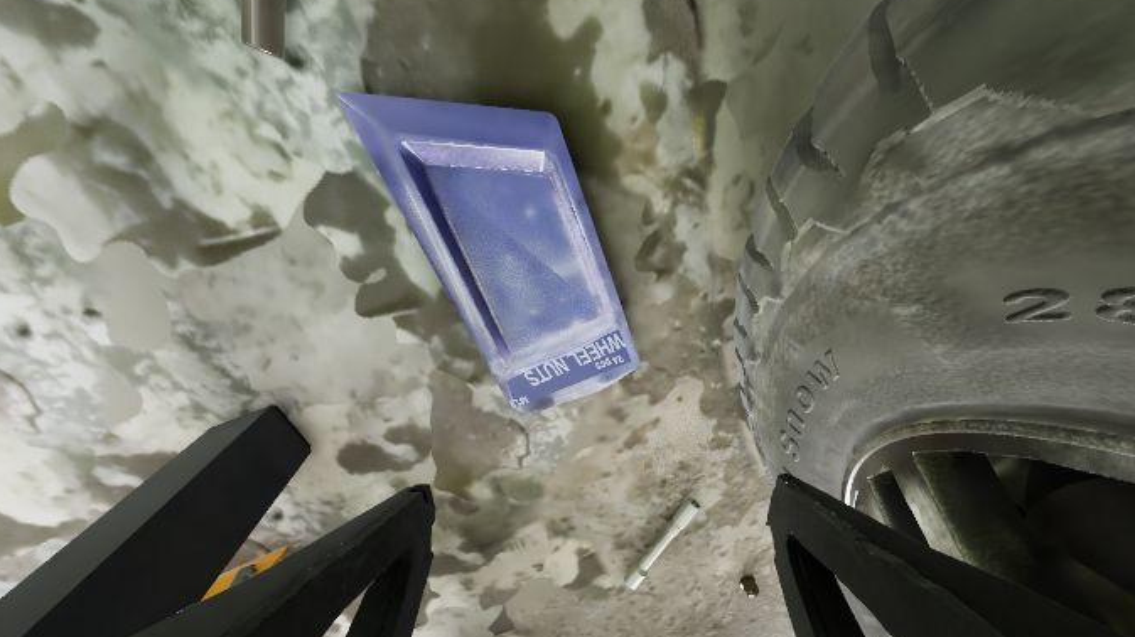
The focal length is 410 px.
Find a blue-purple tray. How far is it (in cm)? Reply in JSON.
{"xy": [467, 201], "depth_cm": 32.6}
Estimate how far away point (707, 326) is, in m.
0.432
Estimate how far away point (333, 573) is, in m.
0.062
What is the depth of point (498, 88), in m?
0.308
